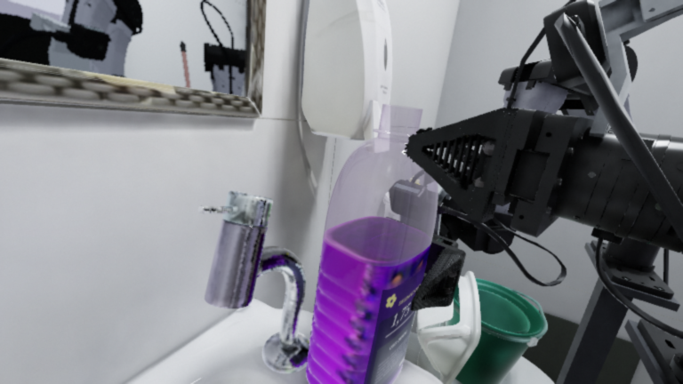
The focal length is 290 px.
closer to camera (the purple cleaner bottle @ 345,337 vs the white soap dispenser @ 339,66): The purple cleaner bottle.
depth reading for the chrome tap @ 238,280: 186 mm.
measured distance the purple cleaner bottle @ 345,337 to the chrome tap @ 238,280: 122 mm.
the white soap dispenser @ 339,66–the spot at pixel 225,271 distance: 293 mm.
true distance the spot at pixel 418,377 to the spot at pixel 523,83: 399 mm.
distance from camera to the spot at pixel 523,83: 391 mm.
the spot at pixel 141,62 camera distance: 225 mm.
